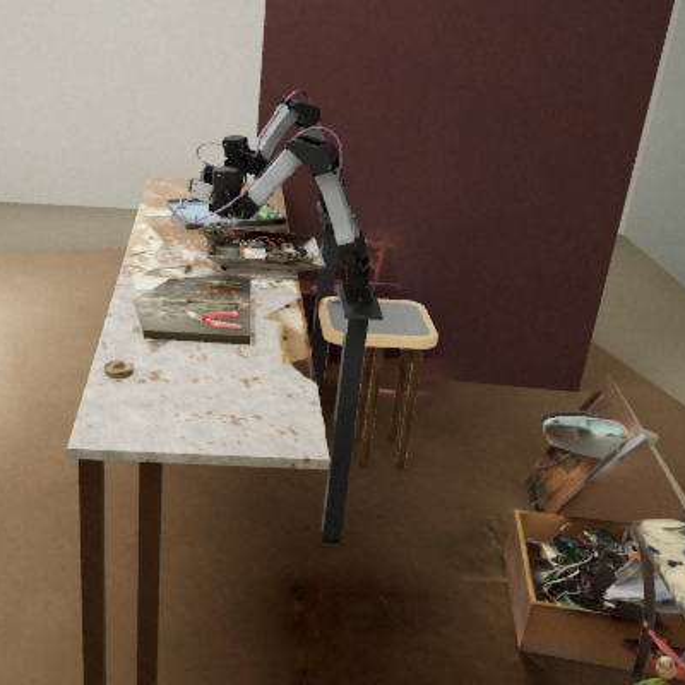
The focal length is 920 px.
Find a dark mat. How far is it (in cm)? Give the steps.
Position in the image: (168, 319)
Endpoints: (133, 303), (249, 310)
Span in the image = √((249 - 133)² + (310 - 303)²) = 116 px
Real span ≈ 30.2 cm
Depth = focal length × real span / span in the image = 920 × 30.2 / 116 = 239.5 cm
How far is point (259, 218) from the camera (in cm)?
312.9
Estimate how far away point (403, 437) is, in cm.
318.7
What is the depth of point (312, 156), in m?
2.351
